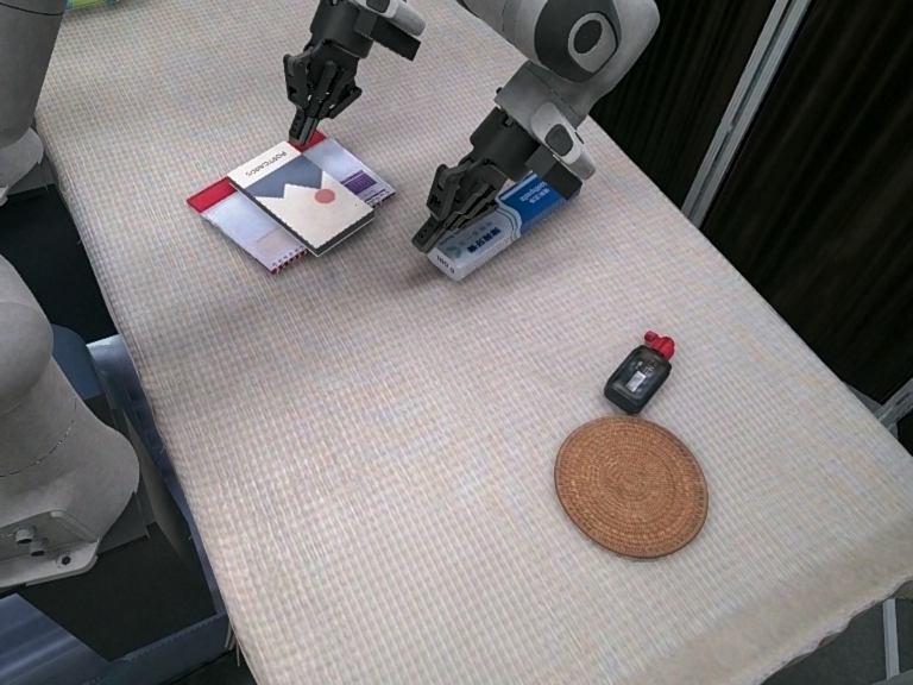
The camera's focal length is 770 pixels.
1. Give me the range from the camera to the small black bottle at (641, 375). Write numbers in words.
Eight hundred forty-nine millimetres
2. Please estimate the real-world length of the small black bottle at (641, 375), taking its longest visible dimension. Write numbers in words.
Eighty millimetres
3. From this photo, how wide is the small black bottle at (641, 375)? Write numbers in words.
Forty-nine millimetres
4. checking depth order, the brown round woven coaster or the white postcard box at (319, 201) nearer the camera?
The brown round woven coaster
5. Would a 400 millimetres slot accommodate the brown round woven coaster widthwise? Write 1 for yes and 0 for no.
1
